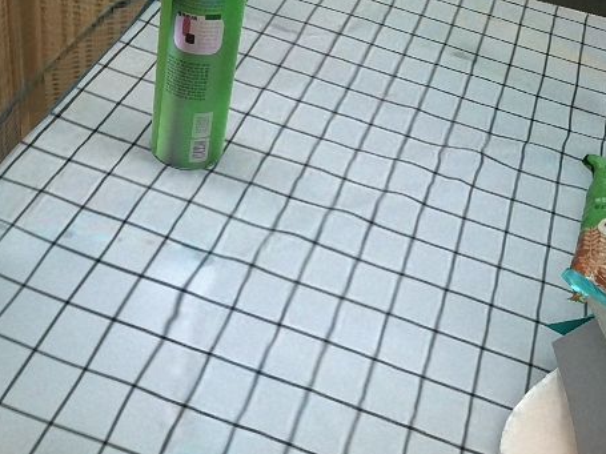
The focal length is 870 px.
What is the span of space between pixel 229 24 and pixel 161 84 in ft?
0.280

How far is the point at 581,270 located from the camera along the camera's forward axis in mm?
754

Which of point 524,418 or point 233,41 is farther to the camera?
point 233,41

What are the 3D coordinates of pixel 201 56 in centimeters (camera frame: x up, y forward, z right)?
(13.7, 69.2, -8.2)

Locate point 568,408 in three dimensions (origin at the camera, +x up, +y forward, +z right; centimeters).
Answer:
(-13.2, 63.9, 19.3)

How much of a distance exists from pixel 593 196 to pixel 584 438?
297 millimetres

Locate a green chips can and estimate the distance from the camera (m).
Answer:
(183, 131), 0.746 m

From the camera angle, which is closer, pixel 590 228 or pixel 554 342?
pixel 554 342

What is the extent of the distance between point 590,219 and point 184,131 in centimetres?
37.5

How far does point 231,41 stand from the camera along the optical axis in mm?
697

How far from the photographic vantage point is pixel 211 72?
706 millimetres

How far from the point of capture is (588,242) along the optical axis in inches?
30.48

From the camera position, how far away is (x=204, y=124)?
0.744 meters

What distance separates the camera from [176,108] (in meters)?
0.731

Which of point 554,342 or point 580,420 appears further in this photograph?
point 554,342

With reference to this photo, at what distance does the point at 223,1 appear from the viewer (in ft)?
2.172

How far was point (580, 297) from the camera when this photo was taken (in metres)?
0.741
